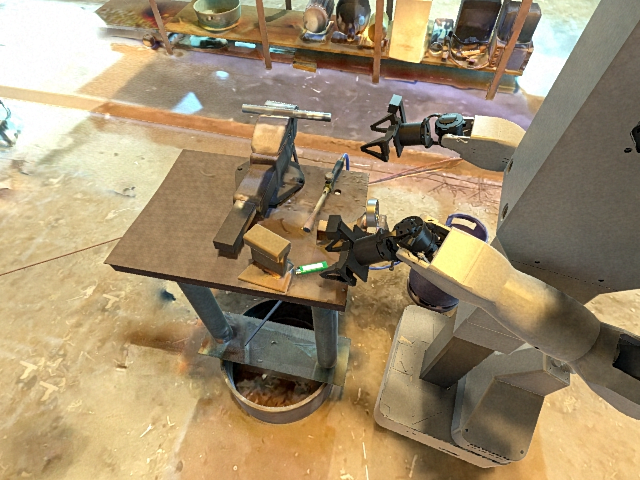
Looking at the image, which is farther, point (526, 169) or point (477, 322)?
point (477, 322)

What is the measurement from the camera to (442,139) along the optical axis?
84.8 cm

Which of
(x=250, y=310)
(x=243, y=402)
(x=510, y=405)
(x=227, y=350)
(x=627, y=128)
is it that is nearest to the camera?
(x=627, y=128)

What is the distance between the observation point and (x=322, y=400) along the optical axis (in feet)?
5.140

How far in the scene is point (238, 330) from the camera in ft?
5.124

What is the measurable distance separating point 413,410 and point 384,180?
148.7 centimetres

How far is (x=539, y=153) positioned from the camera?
0.530m

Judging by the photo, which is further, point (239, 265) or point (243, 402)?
point (243, 402)

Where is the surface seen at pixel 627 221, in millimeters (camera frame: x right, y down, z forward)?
(441, -27, 513)

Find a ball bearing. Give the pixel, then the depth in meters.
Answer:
(372,221), 0.804 meters

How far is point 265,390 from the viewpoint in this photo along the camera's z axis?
62.17 inches

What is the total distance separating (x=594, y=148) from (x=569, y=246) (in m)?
0.197

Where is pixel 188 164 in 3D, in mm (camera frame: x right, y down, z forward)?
(-420, -241, 1145)

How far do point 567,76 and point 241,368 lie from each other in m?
1.585

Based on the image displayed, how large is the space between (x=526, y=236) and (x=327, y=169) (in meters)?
0.666

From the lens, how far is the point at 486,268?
0.595m

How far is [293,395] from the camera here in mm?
1571

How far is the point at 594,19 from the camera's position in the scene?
18.65 inches

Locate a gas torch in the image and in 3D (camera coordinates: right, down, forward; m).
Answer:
(339, 166), at (0.060, -0.228, 1.110)

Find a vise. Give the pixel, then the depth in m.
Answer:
(271, 135), 1.012 m
